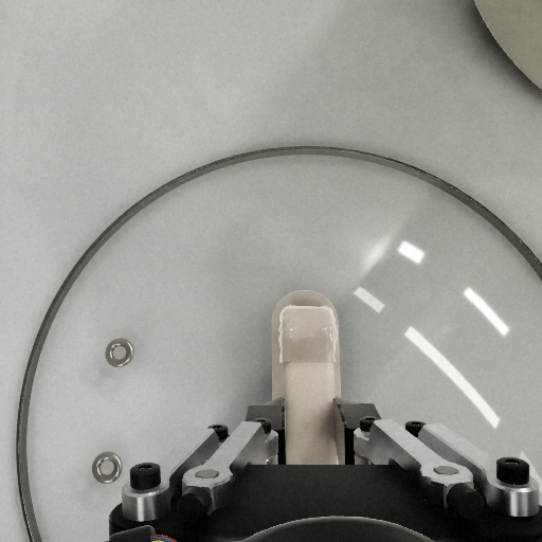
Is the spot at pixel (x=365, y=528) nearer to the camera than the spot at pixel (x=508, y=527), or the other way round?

the spot at pixel (x=365, y=528)

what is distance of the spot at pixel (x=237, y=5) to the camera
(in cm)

33.8 centimeters

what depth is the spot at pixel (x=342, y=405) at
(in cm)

19.6 centimeters

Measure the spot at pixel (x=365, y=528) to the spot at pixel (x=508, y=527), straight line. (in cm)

4.1 centimeters

